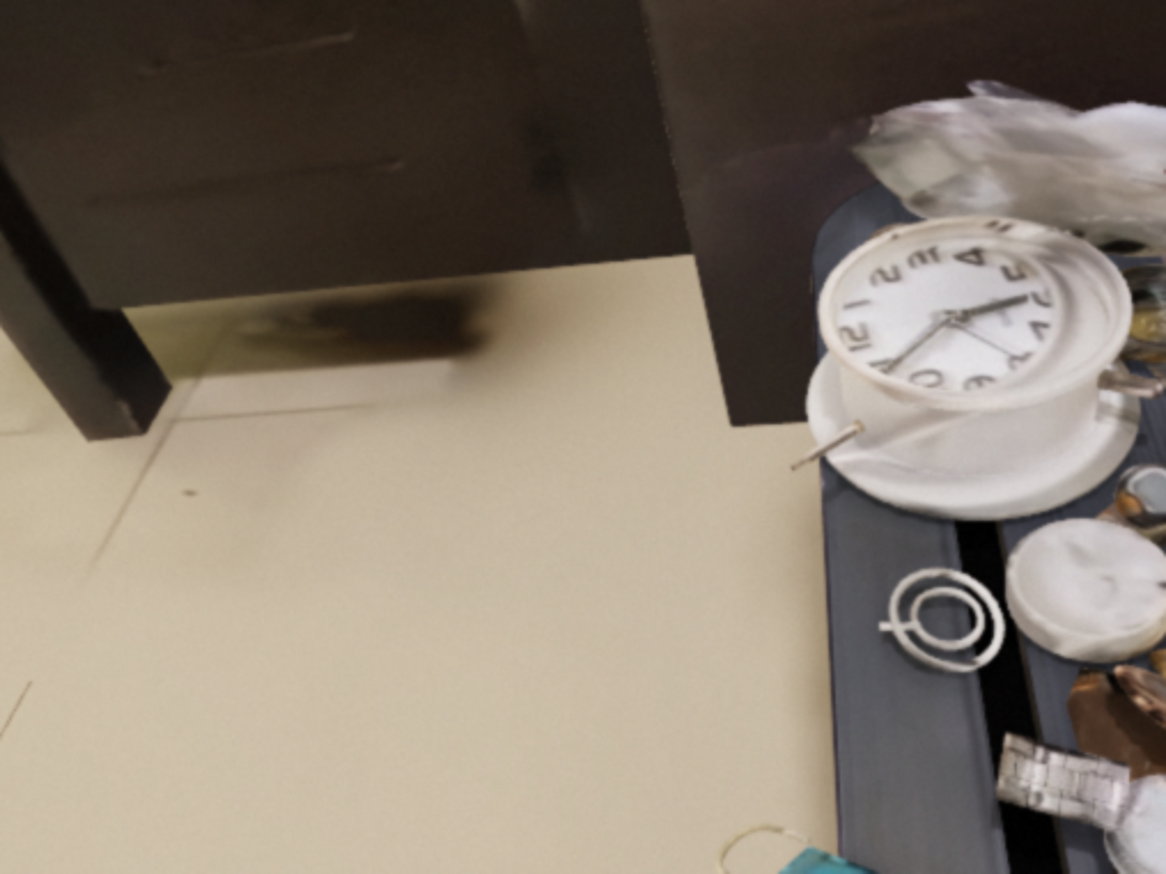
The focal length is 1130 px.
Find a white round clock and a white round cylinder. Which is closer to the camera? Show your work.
White round clock: at (1006, 414), depth ≈ 36.7 cm
White round cylinder: at (1118, 613), depth ≈ 33.2 cm
Depths: 33.2 < 36.7
Closer to the camera: white round cylinder
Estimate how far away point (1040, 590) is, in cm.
34.5
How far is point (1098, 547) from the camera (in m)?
0.352
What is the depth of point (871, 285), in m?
0.426
